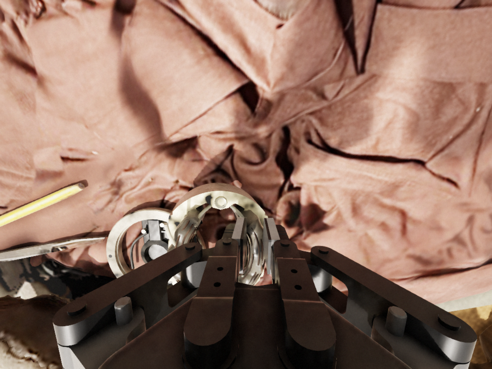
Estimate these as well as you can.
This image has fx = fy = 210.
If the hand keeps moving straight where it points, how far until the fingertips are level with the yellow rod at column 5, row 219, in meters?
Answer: 0.065
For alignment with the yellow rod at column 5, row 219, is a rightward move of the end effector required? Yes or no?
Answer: No.
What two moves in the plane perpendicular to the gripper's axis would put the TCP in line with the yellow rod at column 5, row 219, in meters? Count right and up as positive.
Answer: (-0.268, -0.019)
